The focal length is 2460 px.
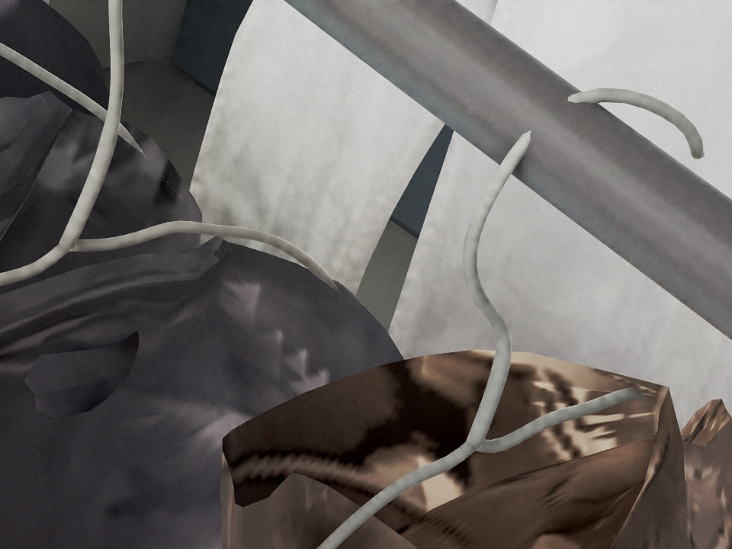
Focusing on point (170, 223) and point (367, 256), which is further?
point (367, 256)

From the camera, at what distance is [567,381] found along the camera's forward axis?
61.2 cm

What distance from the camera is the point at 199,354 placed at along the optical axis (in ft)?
2.259

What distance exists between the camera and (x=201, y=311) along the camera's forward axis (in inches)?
26.79

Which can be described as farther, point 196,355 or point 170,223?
point 196,355

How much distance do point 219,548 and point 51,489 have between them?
67 mm

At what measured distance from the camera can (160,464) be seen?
0.699m

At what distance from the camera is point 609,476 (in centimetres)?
64.7

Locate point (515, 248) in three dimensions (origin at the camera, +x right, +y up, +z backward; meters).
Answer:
(0.060, 0.010, -0.978)

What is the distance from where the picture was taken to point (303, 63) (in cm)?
98.6

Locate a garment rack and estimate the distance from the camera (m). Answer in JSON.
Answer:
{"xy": [646, 186], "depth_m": 0.490}

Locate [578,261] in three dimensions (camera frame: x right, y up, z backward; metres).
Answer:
(0.083, 0.005, -0.961)

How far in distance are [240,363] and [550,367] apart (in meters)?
0.122

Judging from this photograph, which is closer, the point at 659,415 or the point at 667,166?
the point at 667,166

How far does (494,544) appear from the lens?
66.9cm

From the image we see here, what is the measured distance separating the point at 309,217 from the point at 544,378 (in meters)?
0.396

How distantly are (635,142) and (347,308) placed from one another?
0.811ft

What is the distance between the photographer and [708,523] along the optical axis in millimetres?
689
